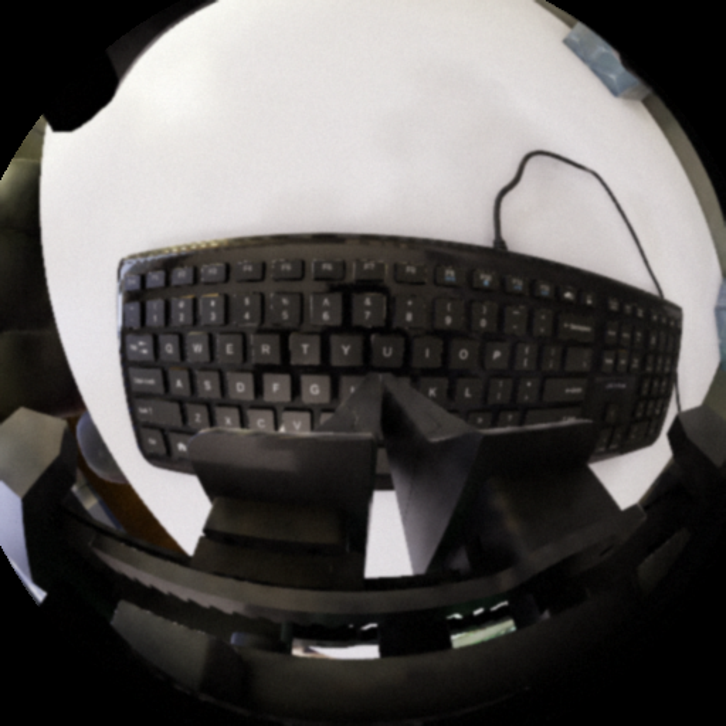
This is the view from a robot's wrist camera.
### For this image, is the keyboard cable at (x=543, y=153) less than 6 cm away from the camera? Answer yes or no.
No

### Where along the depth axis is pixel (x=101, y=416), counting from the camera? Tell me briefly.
Around 14.7 cm.

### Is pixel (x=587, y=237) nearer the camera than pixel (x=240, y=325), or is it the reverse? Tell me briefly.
Should be pixel (x=240, y=325).

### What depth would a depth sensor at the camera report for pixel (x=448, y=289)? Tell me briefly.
Roughly 12.6 cm from the viewpoint.

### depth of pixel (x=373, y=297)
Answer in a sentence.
Pixel (x=373, y=297) sits about 12.3 cm away.

